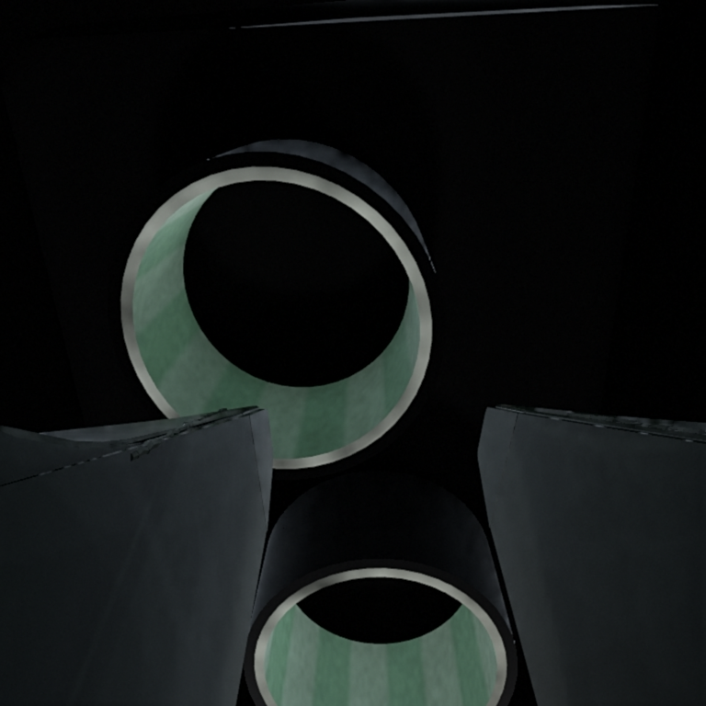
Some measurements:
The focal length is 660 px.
<question>What's the camera's distance to the black tape roll at <303, 439> in centimetres?</question>
<answer>19.0 cm</answer>
<question>Estimate the distance from the camera to the spot at pixel <356, 32>. Answer in centimetres.</question>
<answer>18.8 cm</answer>
<question>what is distance between the black tape roll at <303, 439> and the spot at pixel <356, 32>
Answer in centimetres.</question>
<answer>11.8 cm</answer>
